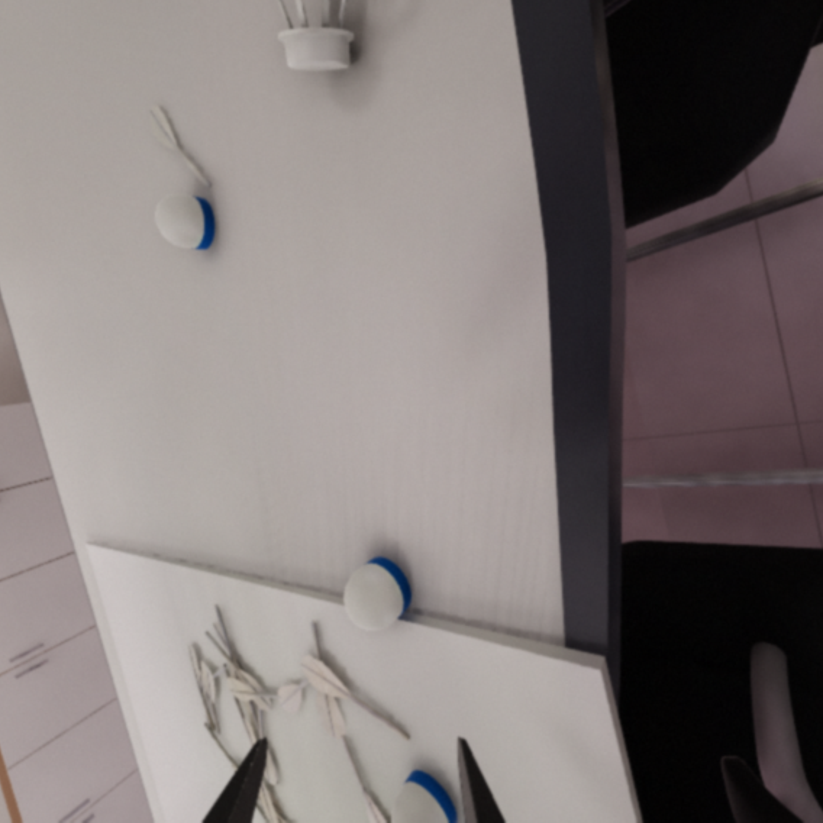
Find the left/right offset of the white feather at x=315, y=670 relative to the tips of the gripper. Use meters. Answer in JSON. Count left as positive.
Answer: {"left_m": 0.036}
What forward advance puts the fingertips level with the white feather at x=315, y=670, in meters? Answer in JSON.
Answer: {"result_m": 0.121}
For alignment with the surface at x=89, y=349, what lateral step should the arm take, in meters? Answer in JSON. Count left as positive.
Answer: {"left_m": 0.278}
Find: distance between gripper tips and the surface at x=415, y=200. Use meters. Answer in JSON.
Answer: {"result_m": 0.155}
Along the gripper's pointing direction, would the surface at x=89, y=349 lie beyond a 0.7 metres advance? Answer in JSON.
Answer: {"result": false}
How far forward is the surface at x=132, y=594, measured from the fingertips along where the gripper points, in meters? Answer in JSON.
Answer: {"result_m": 0.311}
How far does the surface at x=132, y=594 sit to either side of the jaws, in meters? Answer in JSON. Positive means left.
Answer: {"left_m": 0.269}
